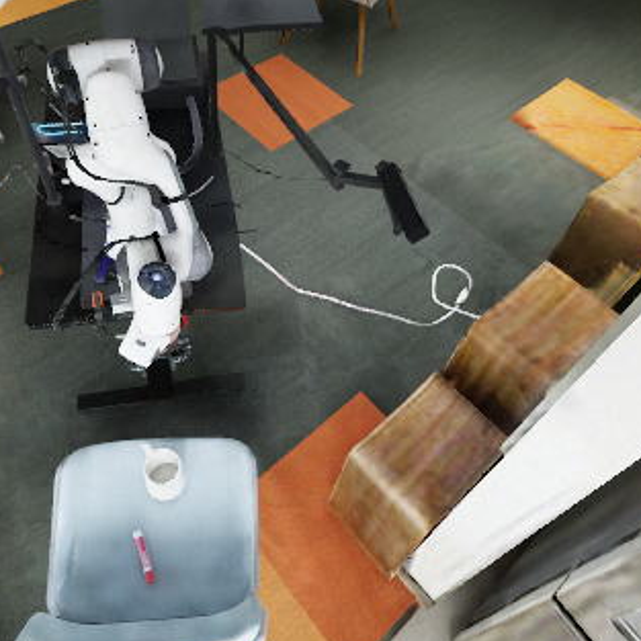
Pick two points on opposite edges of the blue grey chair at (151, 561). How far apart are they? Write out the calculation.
Physical span ≈ 47.1 cm
Edges: (49, 568), (257, 555)
Span in the image = √((257 - 49)² + (568 - 555)²) = 208 px
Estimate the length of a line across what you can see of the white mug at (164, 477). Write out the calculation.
Physical span ≈ 11.8 cm
Edges: (162, 448), (166, 499)
Span in the image = √((166 - 162)² + (499 - 448)²) = 51 px
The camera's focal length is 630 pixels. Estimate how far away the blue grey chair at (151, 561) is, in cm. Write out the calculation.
Distance from the camera = focal length × physical span / span in the image = 630 × 47.1 / 208 = 142.7 cm
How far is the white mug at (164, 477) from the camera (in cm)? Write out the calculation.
Distance from the camera = focal length × physical span / span in the image = 630 × 11.8 / 51 = 145.8 cm
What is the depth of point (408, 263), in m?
2.845
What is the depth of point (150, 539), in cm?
149.9
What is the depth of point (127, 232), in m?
1.643
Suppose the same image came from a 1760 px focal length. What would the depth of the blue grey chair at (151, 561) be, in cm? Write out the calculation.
Distance from the camera = focal length × physical span / span in the image = 1760 × 47.1 / 208 = 398.5 cm
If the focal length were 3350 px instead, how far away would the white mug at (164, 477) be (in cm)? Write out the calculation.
Distance from the camera = focal length × physical span / span in the image = 3350 × 11.8 / 51 = 775.1 cm
